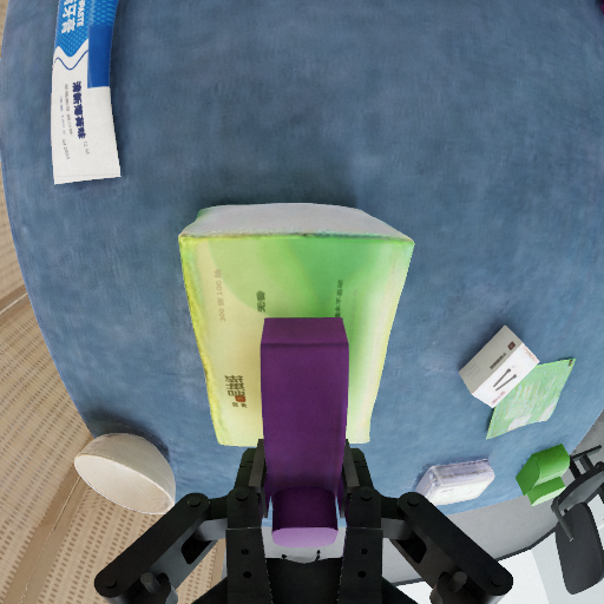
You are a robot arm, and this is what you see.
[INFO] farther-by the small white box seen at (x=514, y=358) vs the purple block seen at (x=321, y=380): 91 millimeters
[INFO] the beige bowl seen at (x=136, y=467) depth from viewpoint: 232 millimeters
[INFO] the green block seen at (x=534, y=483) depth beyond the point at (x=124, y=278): 93 millimeters
